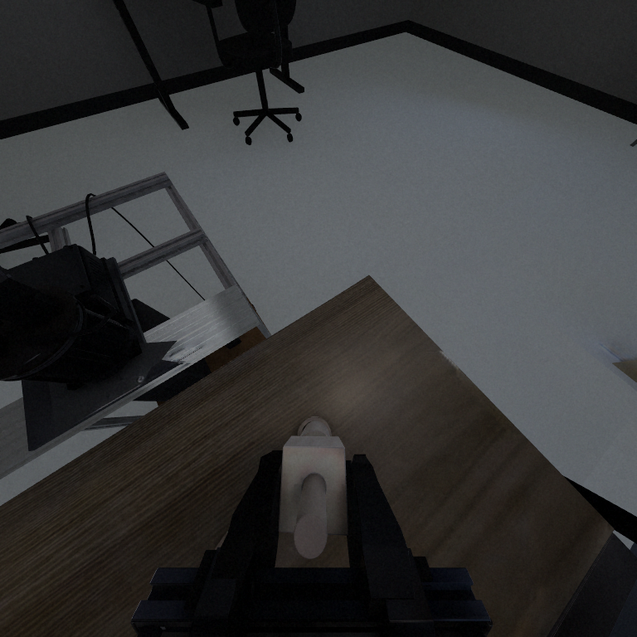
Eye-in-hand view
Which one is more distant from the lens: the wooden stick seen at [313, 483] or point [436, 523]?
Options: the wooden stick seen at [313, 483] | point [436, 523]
point [436, 523]

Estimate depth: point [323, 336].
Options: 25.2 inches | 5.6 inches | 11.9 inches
11.9 inches

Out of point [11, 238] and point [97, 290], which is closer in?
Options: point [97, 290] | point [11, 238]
point [97, 290]

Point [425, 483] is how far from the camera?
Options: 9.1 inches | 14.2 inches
9.1 inches

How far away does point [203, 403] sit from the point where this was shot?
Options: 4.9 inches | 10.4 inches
10.4 inches

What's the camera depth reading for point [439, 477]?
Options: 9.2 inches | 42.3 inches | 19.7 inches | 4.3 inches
9.2 inches

